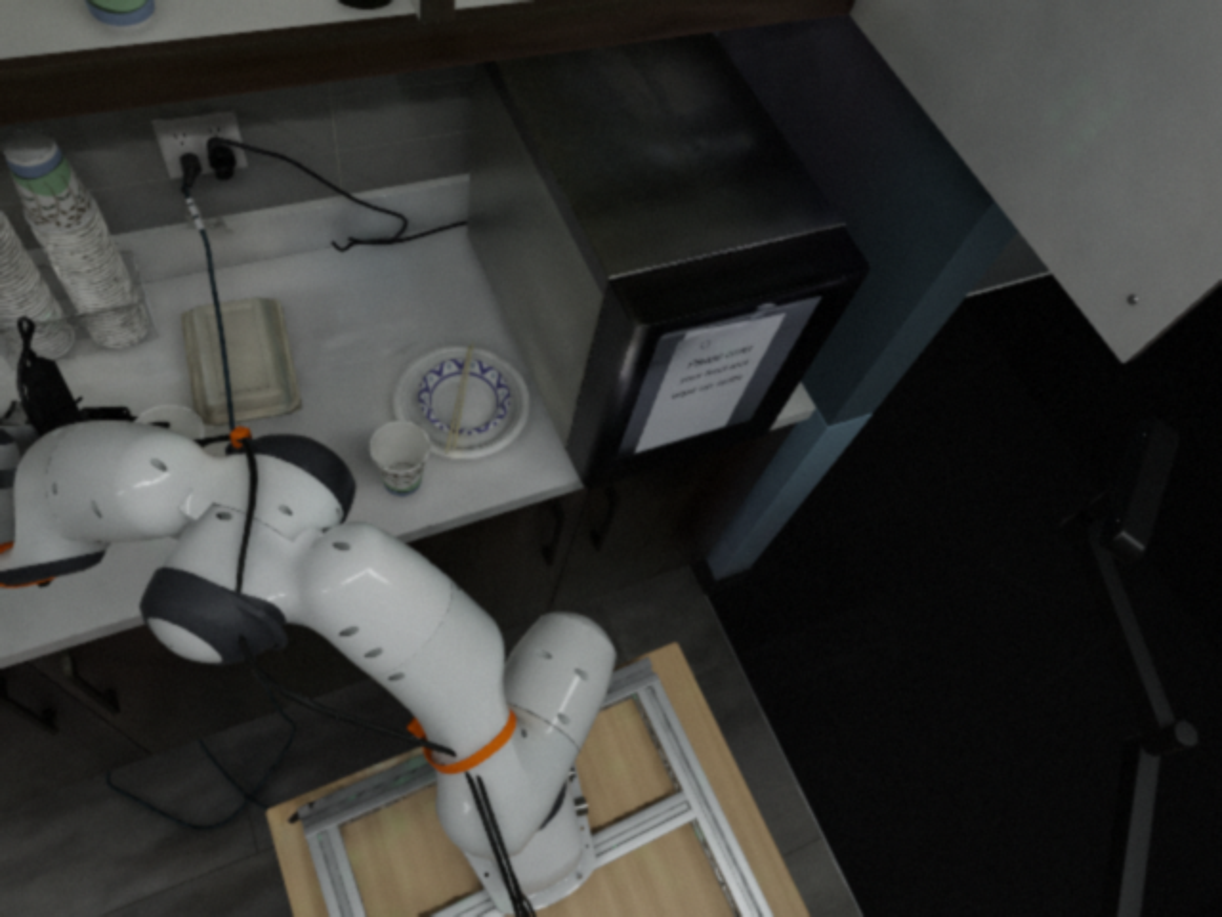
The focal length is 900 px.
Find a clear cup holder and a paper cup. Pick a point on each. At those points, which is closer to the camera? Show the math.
Clear cup holder: pixel (86, 339), depth ≈ 142.1 cm
Paper cup: pixel (44, 207), depth ≈ 120.2 cm
Comparison: 120.2 < 142.1
Answer: paper cup
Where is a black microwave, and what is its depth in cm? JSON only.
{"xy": [713, 255], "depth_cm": 118.1}
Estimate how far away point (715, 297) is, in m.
1.15
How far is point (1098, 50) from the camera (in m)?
0.92
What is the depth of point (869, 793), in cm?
218.9
